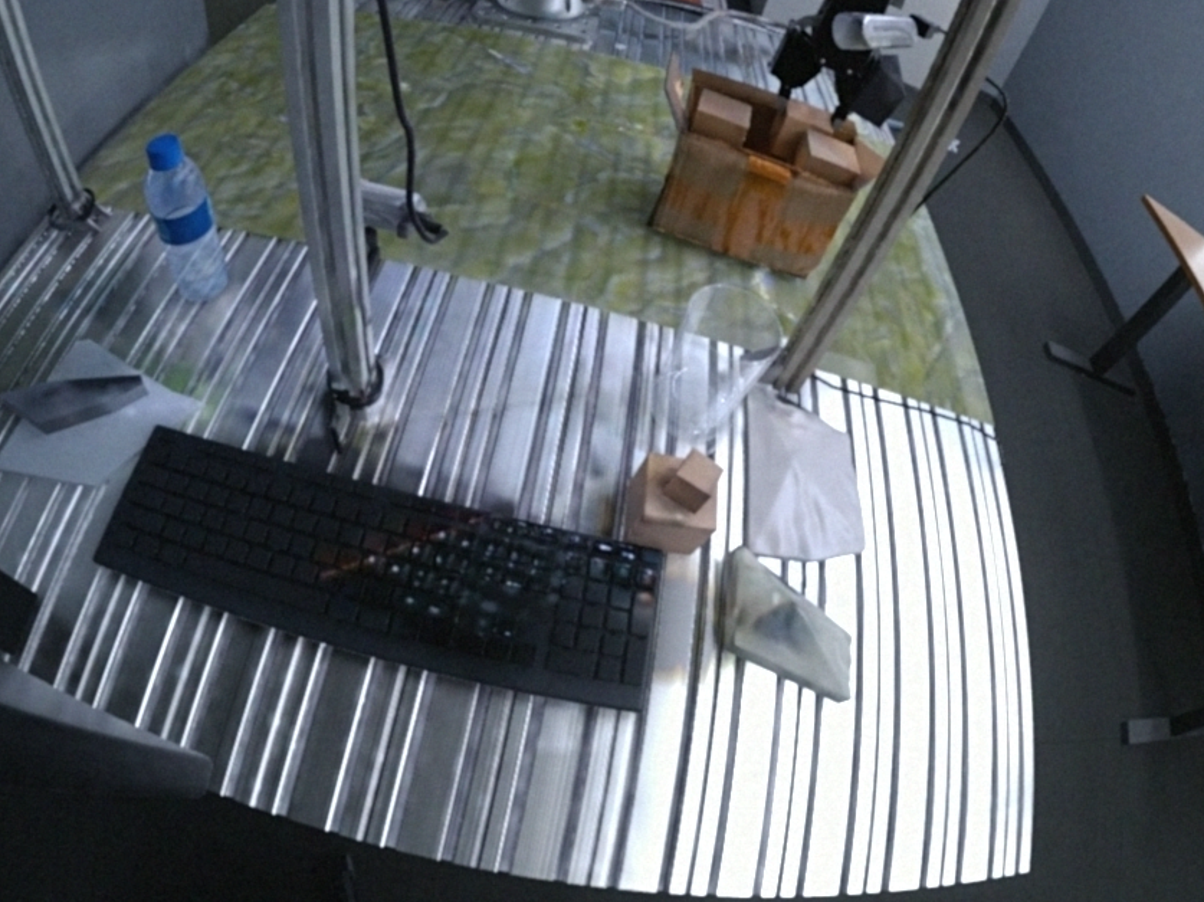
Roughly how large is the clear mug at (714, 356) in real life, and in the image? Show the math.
True span ~ 14.6 cm
Opposite edges: (667, 431), (754, 295)
Span in pixels = sqrt((754 - 667)**2 + (431 - 295)**2) = 161 px
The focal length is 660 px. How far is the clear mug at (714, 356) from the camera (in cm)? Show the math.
Distance = focal length * true span / span in pixels = 660 * 14.6 / 161 = 59.9 cm
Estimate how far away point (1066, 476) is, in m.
1.596
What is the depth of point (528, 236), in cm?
71.8
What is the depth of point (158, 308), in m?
0.607
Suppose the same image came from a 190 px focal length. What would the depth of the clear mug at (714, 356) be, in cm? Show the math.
Distance = focal length * true span / span in pixels = 190 * 14.6 / 161 = 17.2 cm
